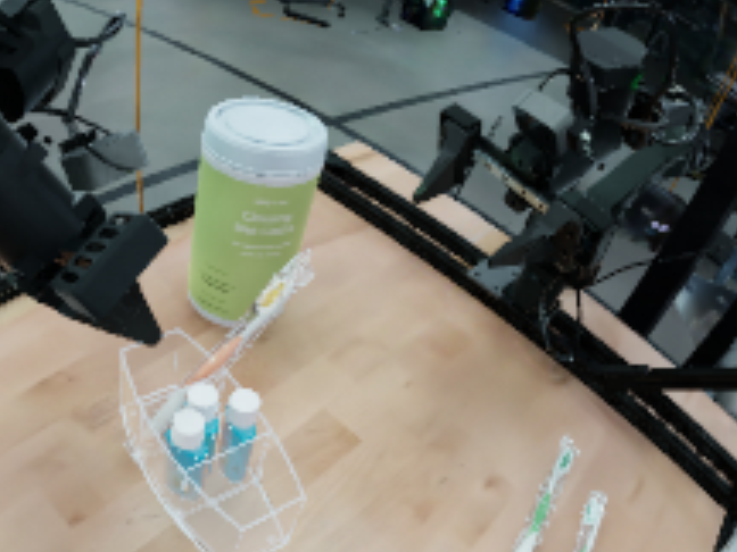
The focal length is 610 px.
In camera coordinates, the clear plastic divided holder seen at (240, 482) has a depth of 44.5 centimeters.
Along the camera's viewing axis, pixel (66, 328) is 54.1 centimeters out.
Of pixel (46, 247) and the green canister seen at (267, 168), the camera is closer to pixel (46, 247).
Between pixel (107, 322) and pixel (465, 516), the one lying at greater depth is pixel (465, 516).
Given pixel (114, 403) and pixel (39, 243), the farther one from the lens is pixel (114, 403).
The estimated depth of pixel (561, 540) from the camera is 52.1 centimeters.
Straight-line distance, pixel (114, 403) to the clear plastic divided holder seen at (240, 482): 14.2 centimeters.
